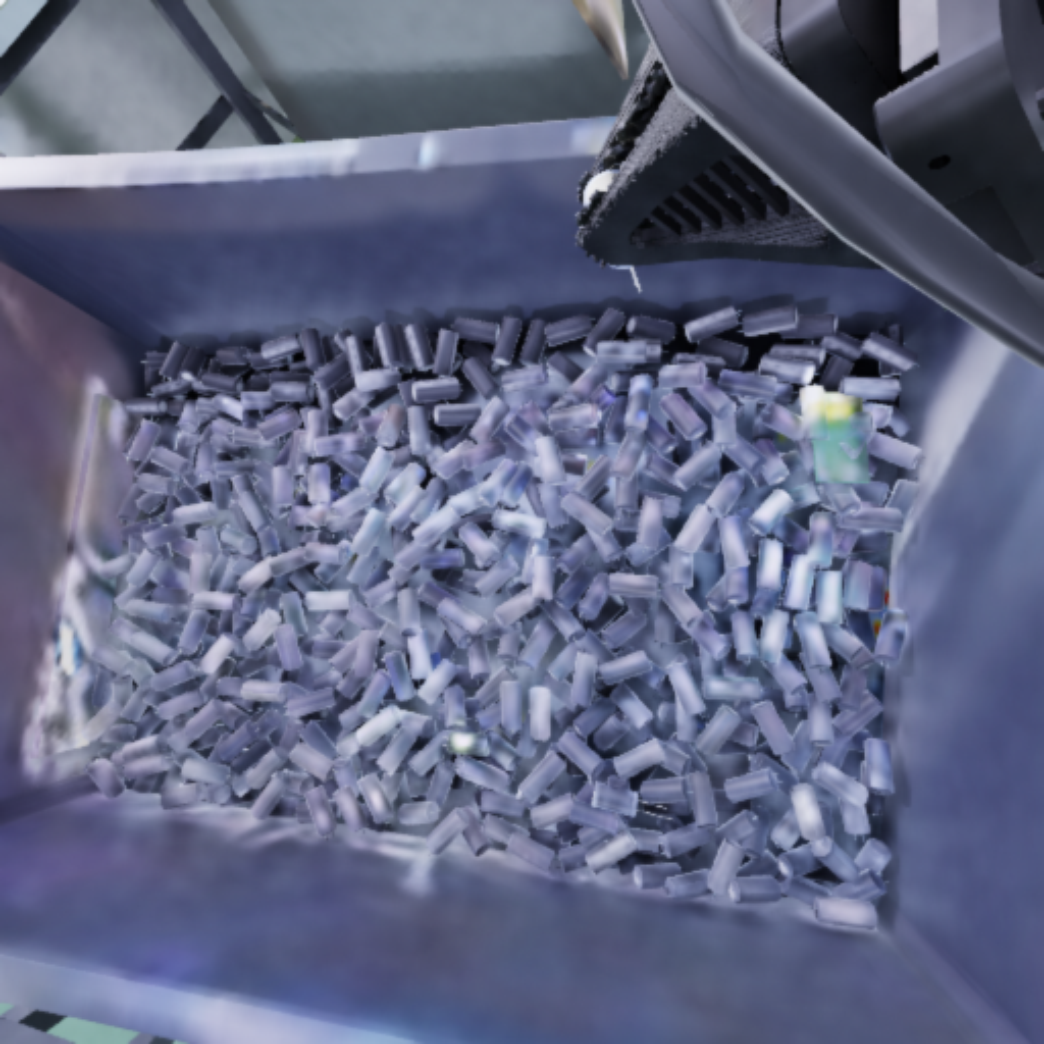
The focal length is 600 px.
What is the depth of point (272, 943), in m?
0.269
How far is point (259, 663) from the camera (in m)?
0.420
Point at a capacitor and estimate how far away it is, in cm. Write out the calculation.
Position in the image: (731, 718)
Endpoints: (702, 752), (733, 710)
Span in pixels = √((733 - 702)² + (752 - 710)²) = 52 px
True span ≈ 3.0 cm
Distance = focal length · true span / span in pixels = 600 · 3.0 / 52 = 34.6 cm
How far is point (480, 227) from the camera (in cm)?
30.0
